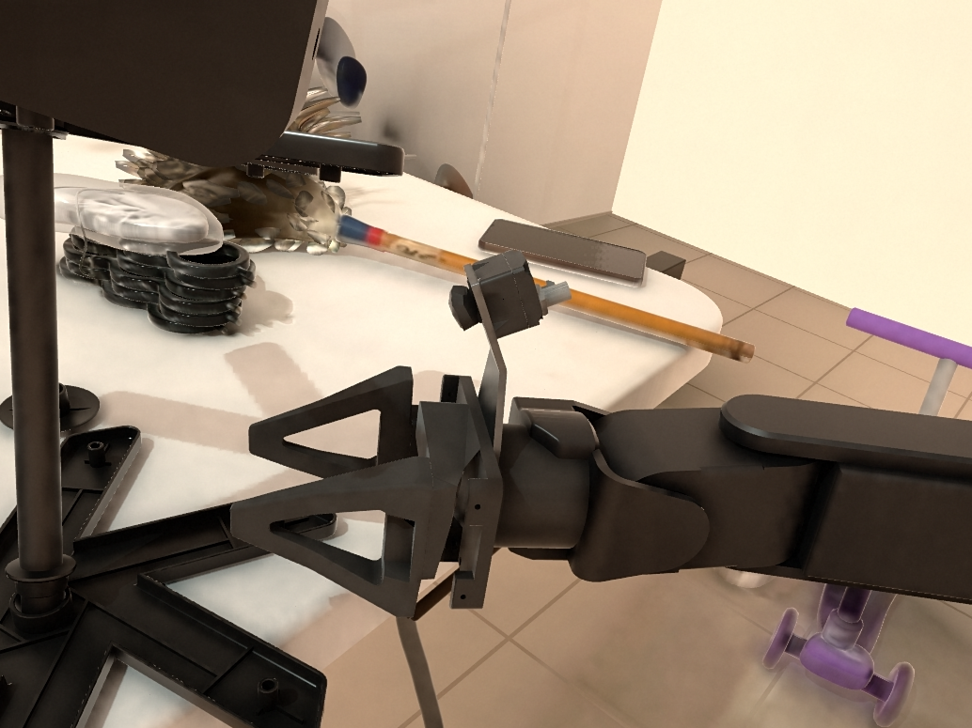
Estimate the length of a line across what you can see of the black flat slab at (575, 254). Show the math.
Physical size ≈ 16.9 cm
Endpoints: (484, 233), (644, 270)
Apparent size = sqrt((644 - 484)^2 + (270 - 233)^2) = 164 px
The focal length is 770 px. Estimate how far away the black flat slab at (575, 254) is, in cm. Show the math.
Distance from the camera = focal length * physical size / apparent size = 770 * 16.9 / 164 = 79.3 cm
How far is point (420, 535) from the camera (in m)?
0.29
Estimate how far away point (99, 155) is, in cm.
82.0
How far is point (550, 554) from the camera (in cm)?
36.1
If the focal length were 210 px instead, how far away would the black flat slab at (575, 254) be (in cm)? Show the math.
Distance from the camera = focal length * physical size / apparent size = 210 * 16.9 / 164 = 21.6 cm
